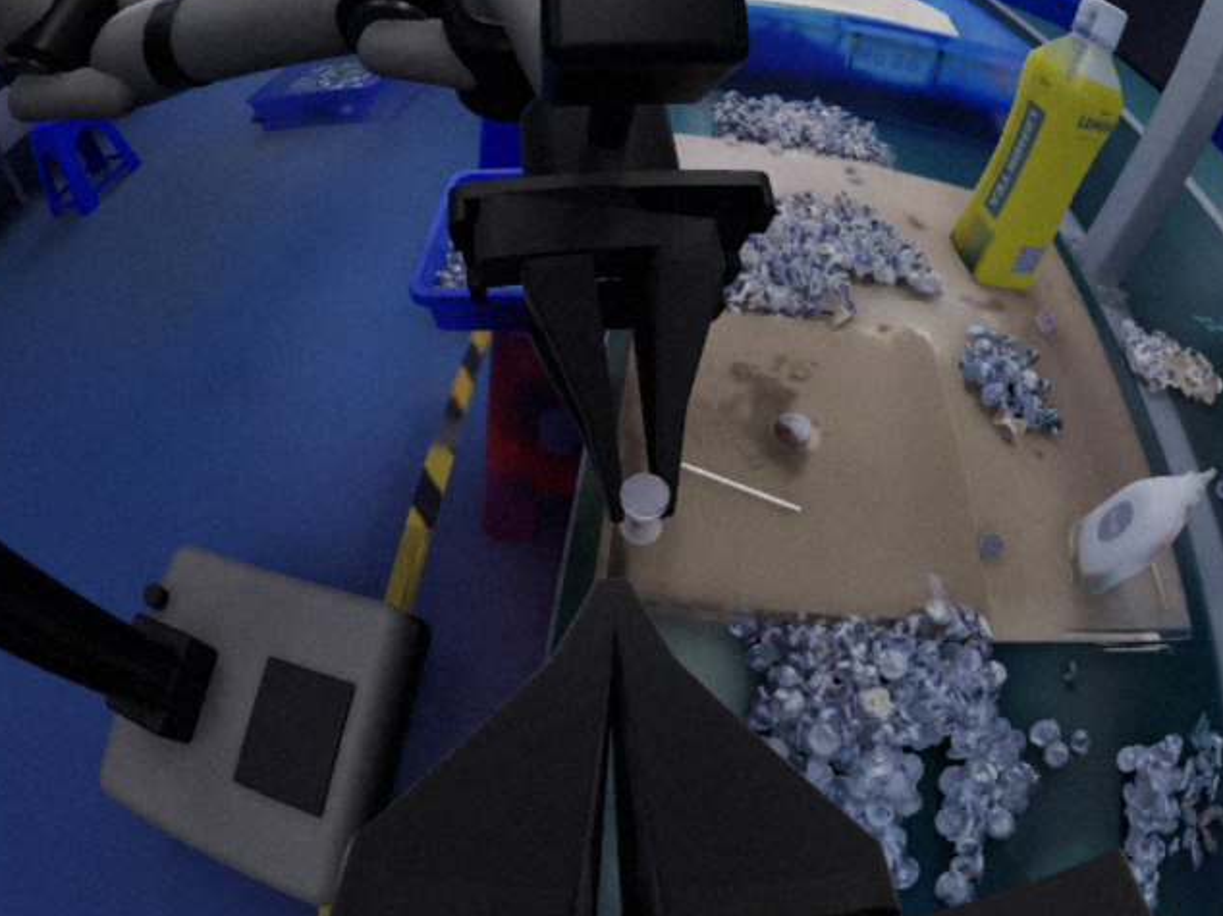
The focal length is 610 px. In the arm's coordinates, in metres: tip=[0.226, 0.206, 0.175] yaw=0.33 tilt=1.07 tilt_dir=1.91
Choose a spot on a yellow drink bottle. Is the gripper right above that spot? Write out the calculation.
Yellow drink bottle: pixel (1031, 178)
Going straight down, the gripper lands at: (608, 711)
Error right in the image ≈ 0.272 m
Error up in the image ≈ 0.285 m
Image right, in the arm's axes = (cos(yaw), sin(yaw)) = (cos(0.33), sin(0.33)) = (0.946, 0.324)
Image up, in the arm's axes = (-sin(yaw), cos(yaw)) = (-0.324, 0.946)
Move = error right * image right + error up * image up = 0.272 * (0.946, 0.324) + 0.285 * (-0.324, 0.946) = (0.165, 0.358) m
New position = tip + move = (0.226, 0.206) + (0.165, 0.358) = (0.391, 0.564) m
Distance to move = sqrt(0.165^2 + 0.358^2) = 0.394 m
Lined up (within 0.02 m)? 0.394 >= 0.02, so no
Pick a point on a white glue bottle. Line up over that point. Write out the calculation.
White glue bottle: pixel (1108, 550)
Going straight down, the gripper lands at: (608, 711)
Error right in the image ≈ 0.251 m
Error up in the image ≈ 0.050 m
Image right, in the arm's axes = (cos(yaw), sin(yaw)) = (cos(0.33), sin(0.33)) = (0.946, 0.324)
Image up, in the arm's axes = (-sin(yaw), cos(yaw)) = (-0.324, 0.946)
Move = error right * image right + error up * image up = 0.251 * (0.946, 0.324) + 0.050 * (-0.324, 0.946) = (0.221, 0.129) m
New position = tip + move = (0.226, 0.206) + (0.221, 0.129) = (0.447, 0.335) m
Distance to move = sqrt(0.221^2 + 0.129^2) = 0.256 m
Lined up before moving (within 0.02 m)? 0.256 >= 0.02, so no
